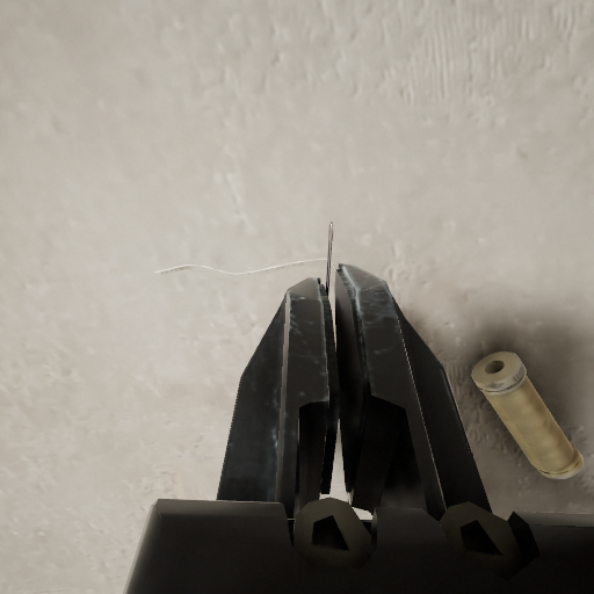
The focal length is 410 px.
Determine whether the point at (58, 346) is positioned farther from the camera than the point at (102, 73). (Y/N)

Y

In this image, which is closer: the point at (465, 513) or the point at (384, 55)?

the point at (465, 513)

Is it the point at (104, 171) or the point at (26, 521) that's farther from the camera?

the point at (26, 521)

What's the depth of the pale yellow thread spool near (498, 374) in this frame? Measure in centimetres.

15.0 cm

